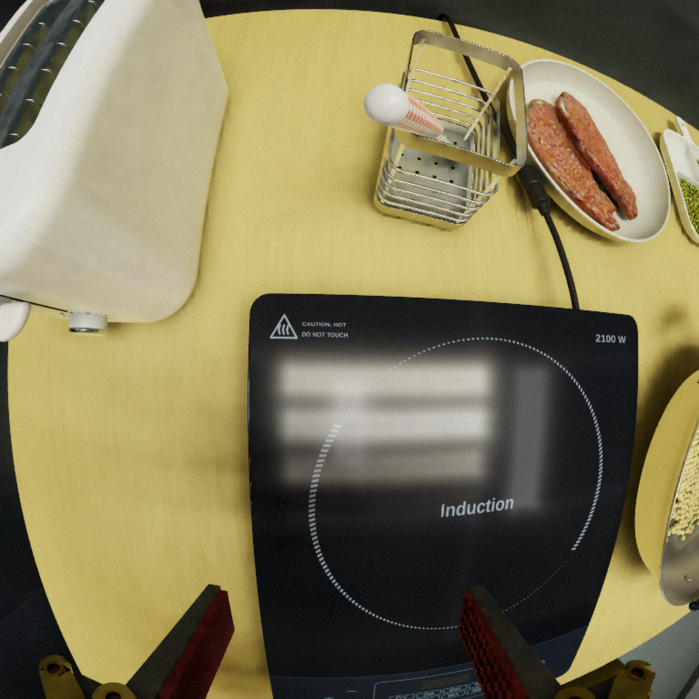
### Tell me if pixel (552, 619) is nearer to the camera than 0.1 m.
No

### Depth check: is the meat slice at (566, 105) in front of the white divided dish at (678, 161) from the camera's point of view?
Yes

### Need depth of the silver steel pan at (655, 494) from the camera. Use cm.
It's 20.8 cm away.

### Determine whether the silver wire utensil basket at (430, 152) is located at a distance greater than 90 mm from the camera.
Yes

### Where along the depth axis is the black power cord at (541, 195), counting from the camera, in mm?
That's 230 mm.

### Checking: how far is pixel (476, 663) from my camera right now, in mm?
About 79 mm.

